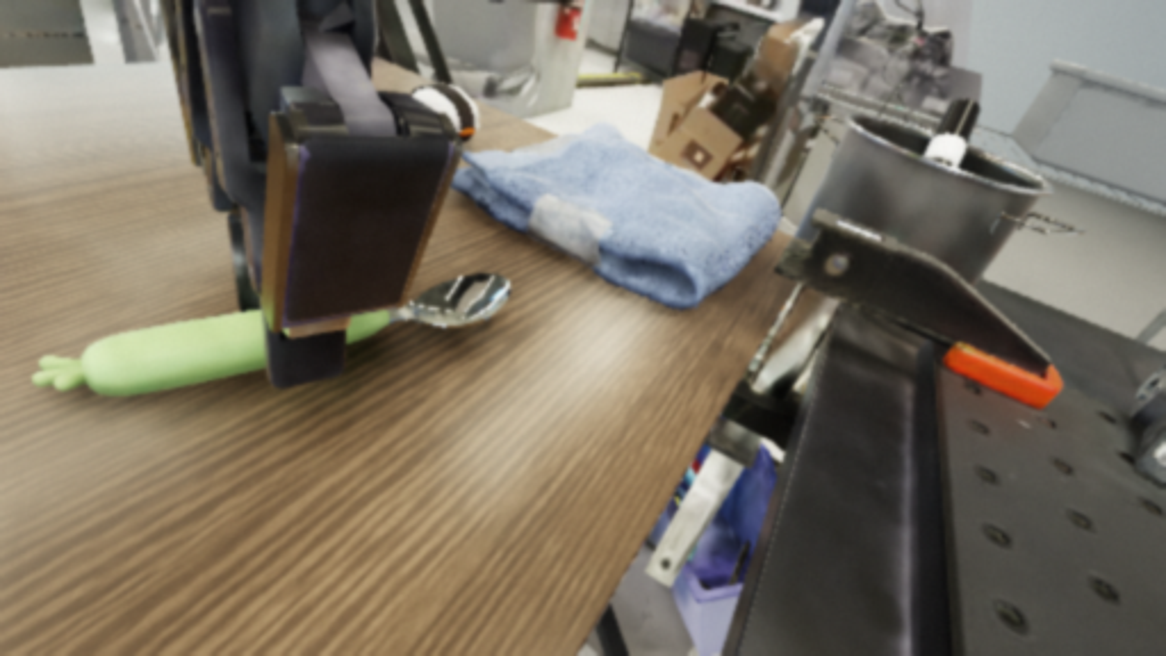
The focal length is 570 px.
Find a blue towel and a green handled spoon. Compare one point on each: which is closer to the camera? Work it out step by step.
Blue towel: at (666, 260), depth ≈ 27.4 cm
Green handled spoon: at (103, 372), depth ≈ 16.2 cm
Comparison: 16.2 < 27.4
Answer: green handled spoon
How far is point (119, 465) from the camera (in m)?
0.154
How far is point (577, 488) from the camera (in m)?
0.184
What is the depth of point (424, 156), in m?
0.108
